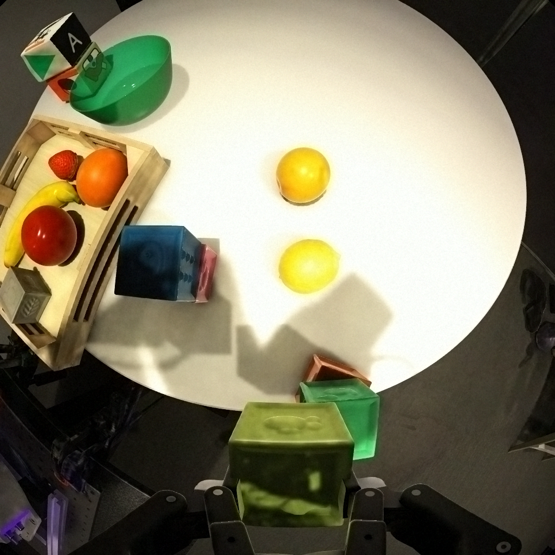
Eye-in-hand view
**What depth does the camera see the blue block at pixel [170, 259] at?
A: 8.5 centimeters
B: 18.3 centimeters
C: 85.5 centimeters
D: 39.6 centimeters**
B

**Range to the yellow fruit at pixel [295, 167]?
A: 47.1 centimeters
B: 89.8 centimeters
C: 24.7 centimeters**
C

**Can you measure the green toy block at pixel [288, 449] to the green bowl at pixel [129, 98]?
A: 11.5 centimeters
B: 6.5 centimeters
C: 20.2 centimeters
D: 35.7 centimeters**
D

